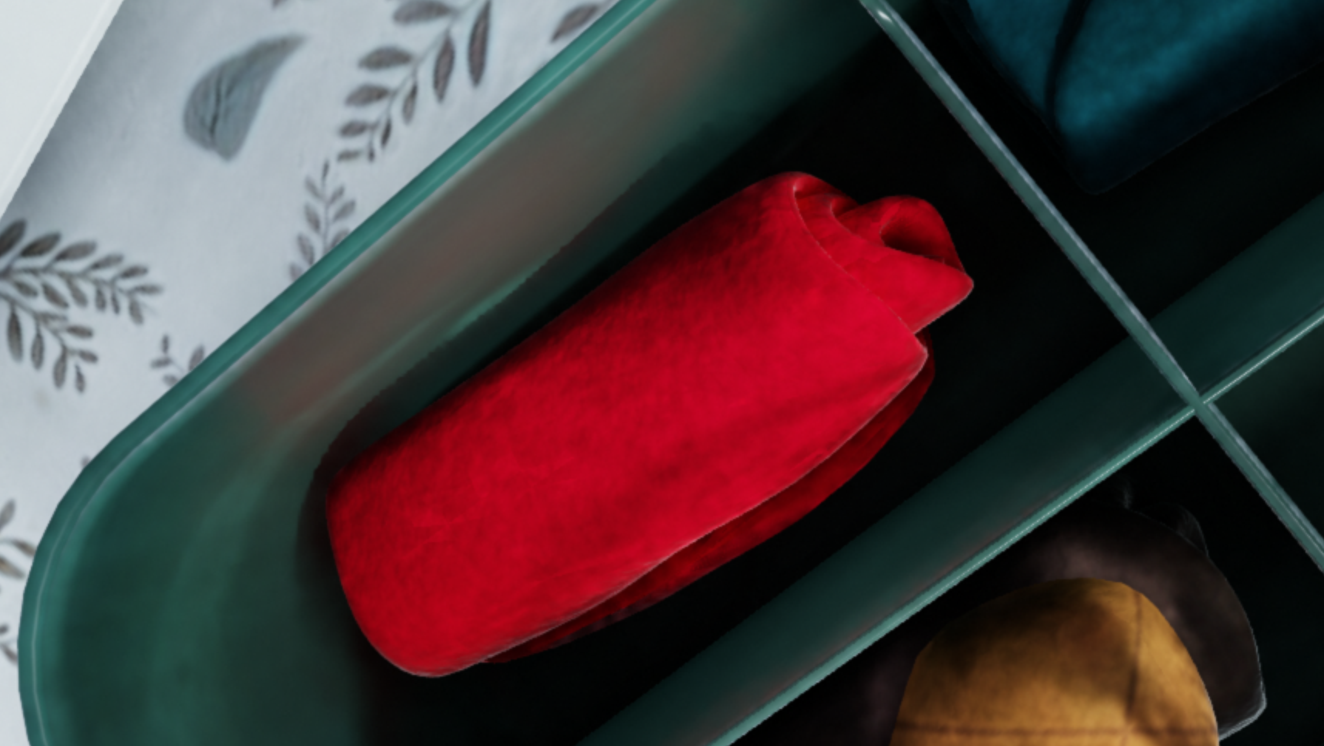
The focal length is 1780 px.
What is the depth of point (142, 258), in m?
0.271
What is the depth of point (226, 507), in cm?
21.7
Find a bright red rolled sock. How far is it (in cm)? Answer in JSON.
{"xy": [763, 379], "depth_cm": 20.0}
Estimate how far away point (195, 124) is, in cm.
26.7
